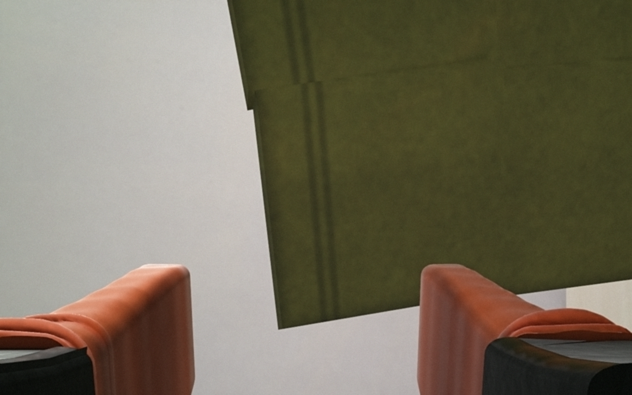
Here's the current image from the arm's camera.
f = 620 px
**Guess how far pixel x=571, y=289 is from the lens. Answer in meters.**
0.682 meters

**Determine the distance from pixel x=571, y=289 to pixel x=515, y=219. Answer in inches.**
21.2 inches

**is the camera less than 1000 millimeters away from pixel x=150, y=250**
yes

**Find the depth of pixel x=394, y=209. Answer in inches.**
7.4 inches

